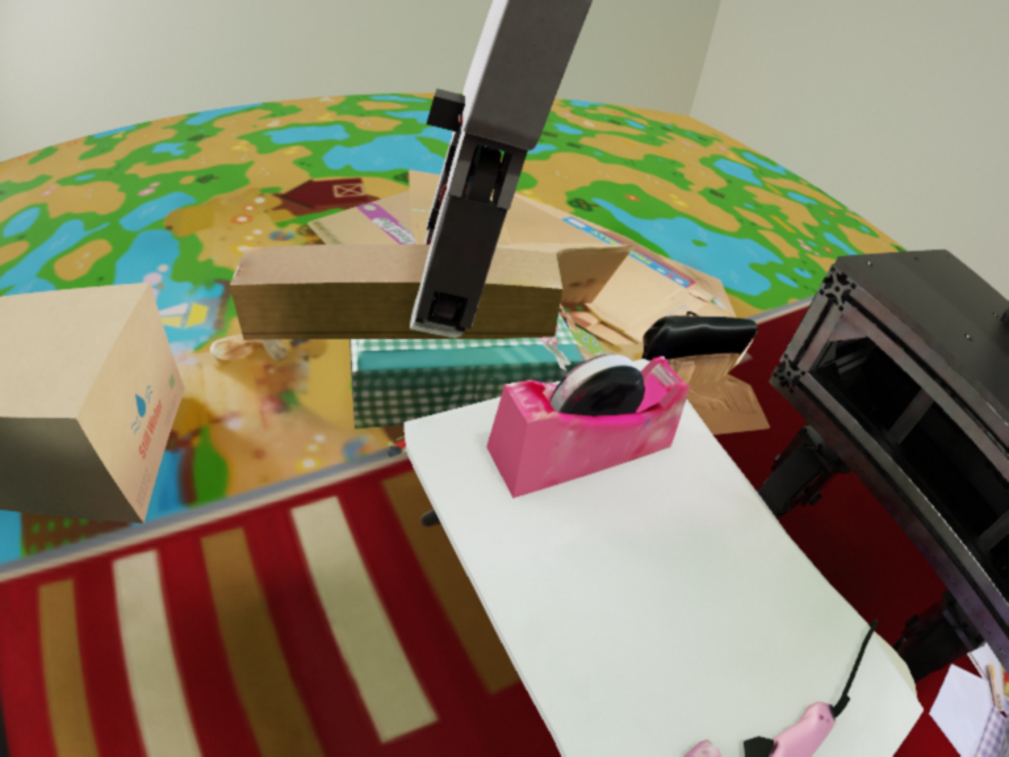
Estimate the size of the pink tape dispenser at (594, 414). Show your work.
Physical size ≈ 18.9 cm
Opposite edges: (487, 448), (689, 385)
Size in pixels = sqrt((689 - 487)^2 + (448 - 385)^2) = 212 px
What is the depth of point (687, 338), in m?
0.824
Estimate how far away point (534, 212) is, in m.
1.327
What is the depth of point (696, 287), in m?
1.180
